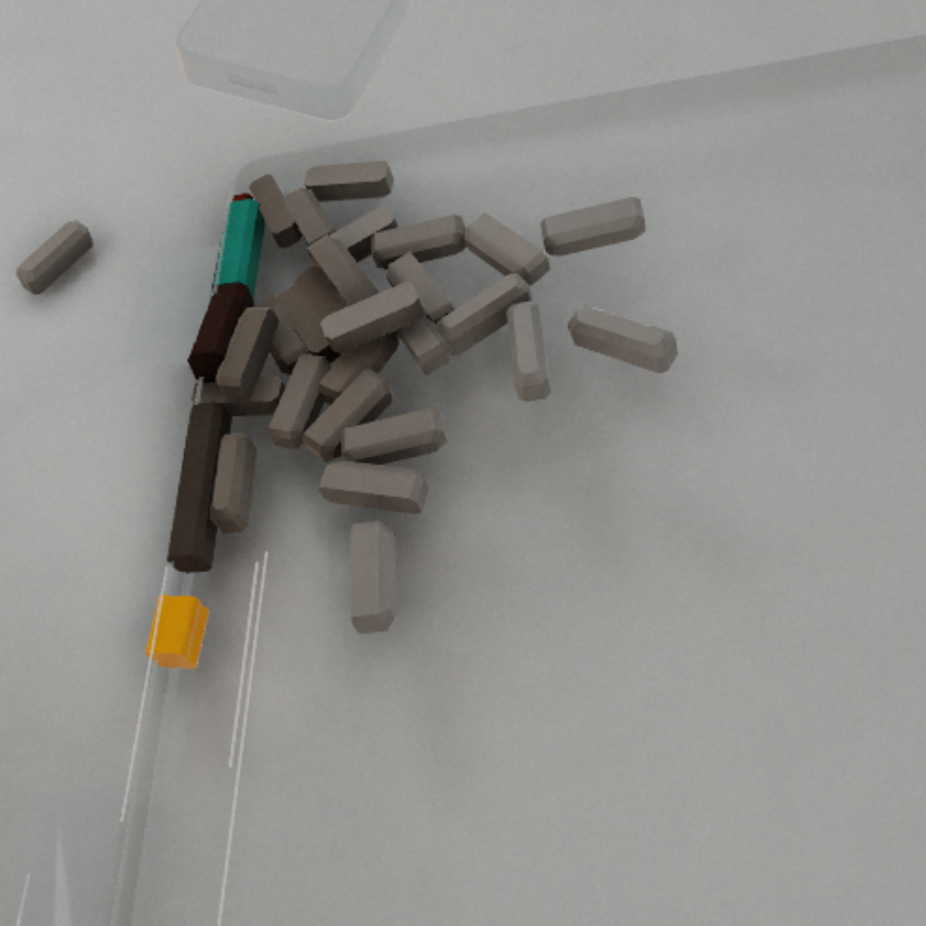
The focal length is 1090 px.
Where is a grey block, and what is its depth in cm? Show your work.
Pixel: (334, 377)
Opposite edges: (319, 390), (399, 337)
Size in the image = sqrt((399 - 319)^2 + (390 - 337)^2) = 96 px
Actual size: about 2.1 cm
Distance from the camera = focal length * actual size / size in the image = 1090 * 2.1 / 96 = 23.8 cm
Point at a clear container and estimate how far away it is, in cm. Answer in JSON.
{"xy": [244, 34], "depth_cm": 31.8}
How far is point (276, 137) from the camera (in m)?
0.299
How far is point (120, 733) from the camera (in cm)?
22.7
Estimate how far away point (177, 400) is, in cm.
26.3
